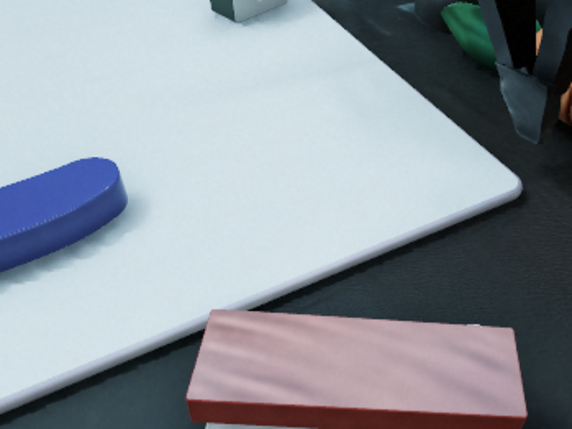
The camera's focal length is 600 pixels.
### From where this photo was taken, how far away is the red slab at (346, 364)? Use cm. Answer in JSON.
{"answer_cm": 13.9}

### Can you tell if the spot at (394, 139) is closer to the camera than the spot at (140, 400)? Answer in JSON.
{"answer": false}

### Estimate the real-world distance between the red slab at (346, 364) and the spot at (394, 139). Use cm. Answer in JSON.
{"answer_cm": 12.4}

